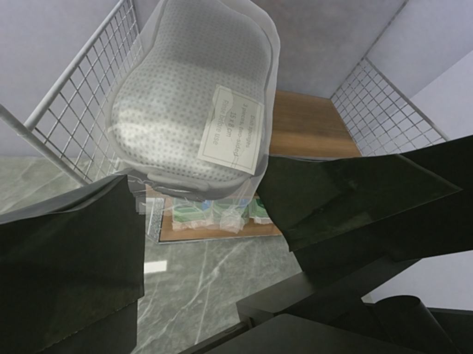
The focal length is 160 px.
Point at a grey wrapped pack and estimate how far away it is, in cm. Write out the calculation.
Pixel: (187, 138)
Edge pixels: (100, 102), (272, 120)
Size in pixels = √((272 − 100)² + (120 − 102)²) = 173 px
Physical size ≈ 8.2 cm
Depth = focal length × physical size / size in pixels = 160 × 8.2 / 173 = 7.6 cm
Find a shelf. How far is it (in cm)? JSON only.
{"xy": [311, 129], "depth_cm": 22.9}
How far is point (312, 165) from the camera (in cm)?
6.5
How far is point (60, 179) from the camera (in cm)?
34.9
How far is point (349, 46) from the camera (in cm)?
24.3
